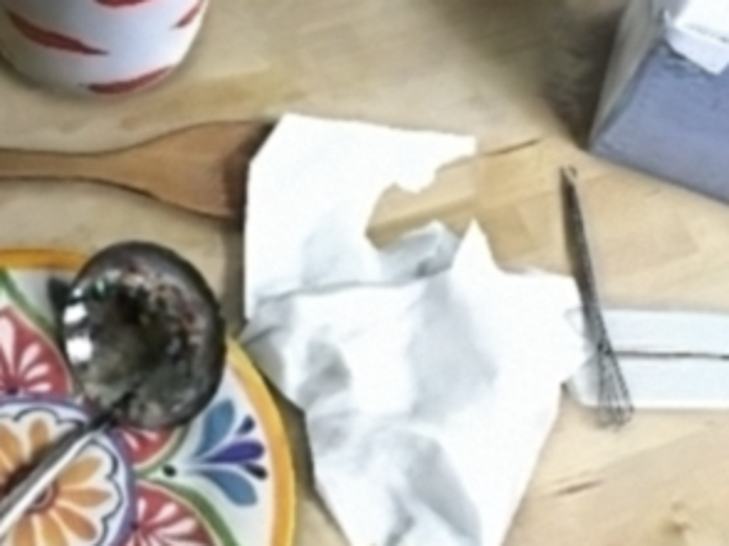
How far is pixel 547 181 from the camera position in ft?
3.08

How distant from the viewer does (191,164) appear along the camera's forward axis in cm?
88.0

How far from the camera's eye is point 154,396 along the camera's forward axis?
0.80m

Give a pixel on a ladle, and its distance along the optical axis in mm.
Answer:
(149,349), 805 mm

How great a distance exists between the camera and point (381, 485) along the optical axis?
80.7 centimetres

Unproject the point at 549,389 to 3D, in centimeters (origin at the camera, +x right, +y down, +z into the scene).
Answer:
(10.1, 6.4, 85.1)

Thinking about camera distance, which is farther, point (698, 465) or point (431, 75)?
point (431, 75)

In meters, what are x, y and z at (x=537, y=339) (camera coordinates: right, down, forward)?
(0.096, 0.037, 0.868)

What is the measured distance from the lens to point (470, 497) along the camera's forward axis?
2.615ft

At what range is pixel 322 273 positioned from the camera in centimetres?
86.7

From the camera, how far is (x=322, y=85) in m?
0.94

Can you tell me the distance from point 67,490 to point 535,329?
0.915 ft

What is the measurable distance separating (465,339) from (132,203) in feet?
0.67

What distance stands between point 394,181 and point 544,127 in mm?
109

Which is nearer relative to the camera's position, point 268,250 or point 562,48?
point 268,250

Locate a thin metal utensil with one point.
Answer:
(586, 253)

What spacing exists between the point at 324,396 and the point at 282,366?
2.8 centimetres

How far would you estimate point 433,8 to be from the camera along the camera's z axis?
0.98 meters

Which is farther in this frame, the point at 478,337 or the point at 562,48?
the point at 562,48

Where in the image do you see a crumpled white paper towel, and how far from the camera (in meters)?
(436,443), 0.801 meters
